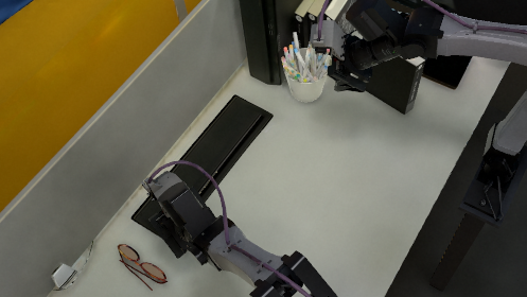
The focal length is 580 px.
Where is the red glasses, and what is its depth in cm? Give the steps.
Position in the image: (161, 275)
Edges: (118, 245), (160, 284)
Size in pixels = sqrt((160 - 118)^2 + (284 - 245)^2) = 57 px
True size ≈ 12.7 cm
Distance = focal length * true size / size in pixels = 580 * 12.7 / 57 = 129.2 cm
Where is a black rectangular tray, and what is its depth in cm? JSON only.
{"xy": [251, 137], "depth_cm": 140.9}
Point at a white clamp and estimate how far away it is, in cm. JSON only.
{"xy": [62, 279], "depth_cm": 119.5}
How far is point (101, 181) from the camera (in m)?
1.182
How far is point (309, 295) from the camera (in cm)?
80.5
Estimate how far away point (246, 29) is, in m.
1.346
